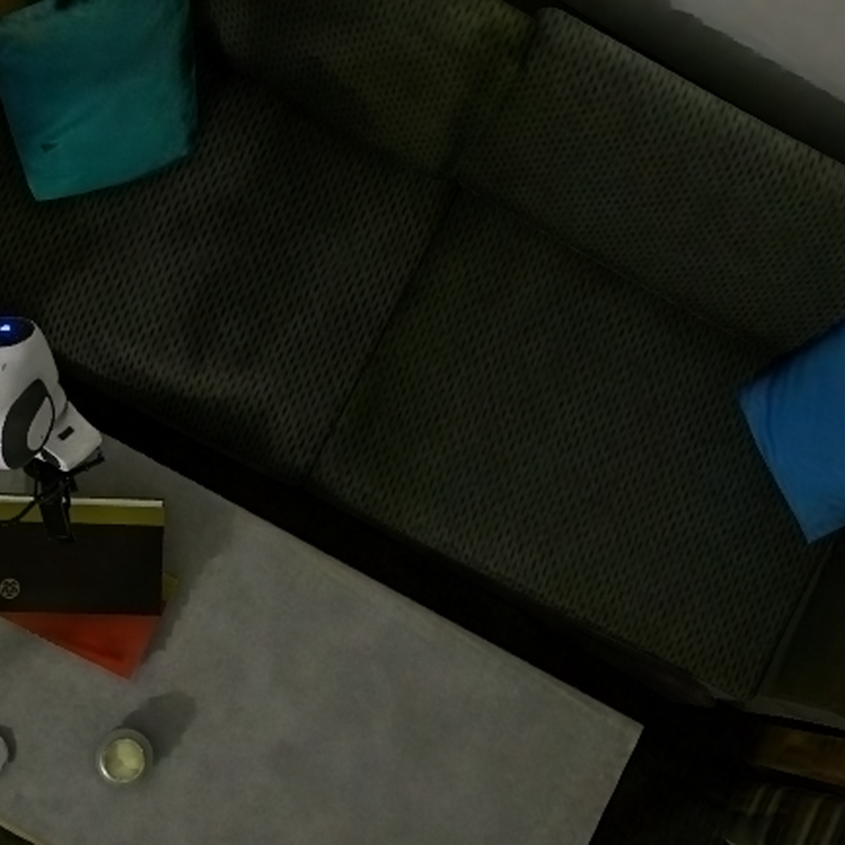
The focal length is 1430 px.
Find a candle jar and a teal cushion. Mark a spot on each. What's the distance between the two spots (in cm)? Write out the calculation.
Candle jar: at (118, 763), depth ≈ 198.3 cm
Teal cushion: at (118, 116), depth ≈ 200.8 cm
Difference in the image plane ≈ 90.4 cm
Depth difference = 200.8 - 198.3 = 2.5 cm
Distance = sqrt(difference in the image plane^2 + depth difference^2) = sqrt(90.4^2 + 2.5^2) = 90.4 cm
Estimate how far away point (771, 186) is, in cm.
191.8
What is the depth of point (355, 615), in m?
2.08
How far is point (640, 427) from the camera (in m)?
2.21
